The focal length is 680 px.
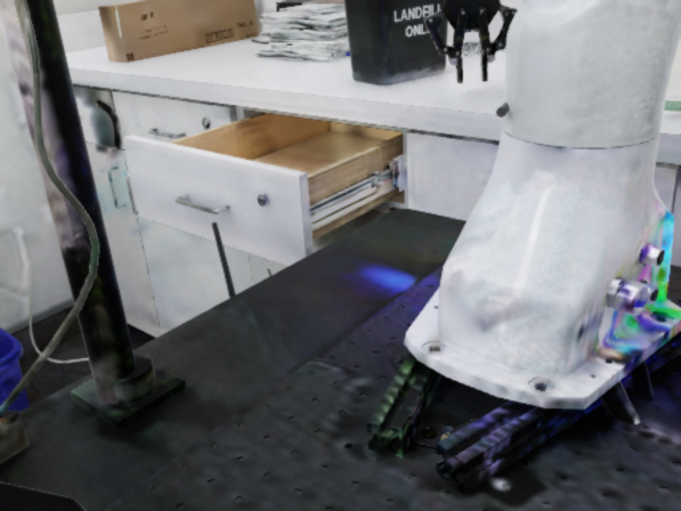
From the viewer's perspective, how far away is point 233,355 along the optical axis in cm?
58.4

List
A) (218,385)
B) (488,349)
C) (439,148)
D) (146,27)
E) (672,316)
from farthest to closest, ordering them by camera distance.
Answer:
(146,27)
(439,148)
(218,385)
(672,316)
(488,349)

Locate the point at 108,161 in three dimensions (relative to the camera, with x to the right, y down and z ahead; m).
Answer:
(-0.597, -0.241, 1.741)

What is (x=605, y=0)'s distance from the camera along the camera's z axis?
0.41 metres

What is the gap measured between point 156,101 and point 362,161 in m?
0.64

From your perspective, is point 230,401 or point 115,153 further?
point 115,153

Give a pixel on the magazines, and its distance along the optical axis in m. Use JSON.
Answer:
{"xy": [322, 44], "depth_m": 1.504}

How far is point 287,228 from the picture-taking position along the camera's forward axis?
1.00 metres

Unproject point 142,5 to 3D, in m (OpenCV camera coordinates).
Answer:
(-0.485, -0.612, 1.662)

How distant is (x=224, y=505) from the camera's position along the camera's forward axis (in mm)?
411

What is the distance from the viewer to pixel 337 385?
1.691ft

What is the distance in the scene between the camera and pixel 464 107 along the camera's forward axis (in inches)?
40.12

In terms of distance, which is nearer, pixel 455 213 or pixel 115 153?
pixel 455 213

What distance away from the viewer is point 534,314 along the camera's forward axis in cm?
43.4

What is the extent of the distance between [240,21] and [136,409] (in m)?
1.59

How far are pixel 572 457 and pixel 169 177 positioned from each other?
879mm

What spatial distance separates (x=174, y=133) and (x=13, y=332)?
0.92 metres

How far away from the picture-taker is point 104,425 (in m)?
0.51
